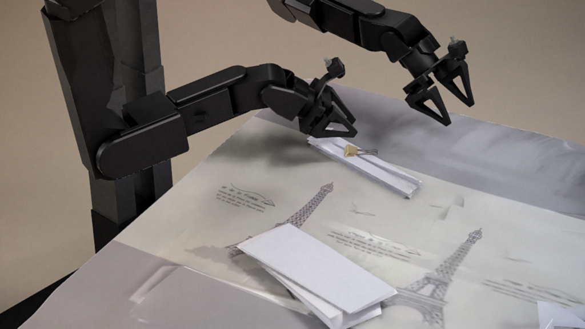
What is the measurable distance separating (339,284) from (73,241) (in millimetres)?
1569

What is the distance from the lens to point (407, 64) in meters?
3.645

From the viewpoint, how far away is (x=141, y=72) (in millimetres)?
3702

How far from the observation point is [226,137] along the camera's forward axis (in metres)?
5.157

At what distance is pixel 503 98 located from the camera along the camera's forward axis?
207.49 inches

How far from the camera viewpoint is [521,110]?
205.45 inches

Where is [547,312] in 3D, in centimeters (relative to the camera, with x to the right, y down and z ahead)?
(40.4, 23.5, 321.3)

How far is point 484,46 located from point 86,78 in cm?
226.9

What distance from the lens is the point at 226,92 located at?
357.4 centimetres

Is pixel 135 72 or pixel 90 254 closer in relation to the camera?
pixel 135 72

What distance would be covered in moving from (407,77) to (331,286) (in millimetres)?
2093

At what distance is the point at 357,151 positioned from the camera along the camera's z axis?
3715 millimetres

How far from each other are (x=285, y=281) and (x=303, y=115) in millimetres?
386

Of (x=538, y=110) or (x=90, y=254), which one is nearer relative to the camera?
(x=90, y=254)

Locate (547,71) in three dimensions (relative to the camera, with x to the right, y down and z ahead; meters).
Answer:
(0.675, -0.246, 5.376)

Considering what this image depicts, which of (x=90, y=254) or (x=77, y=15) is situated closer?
(x=77, y=15)

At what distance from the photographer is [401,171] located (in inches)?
144.22
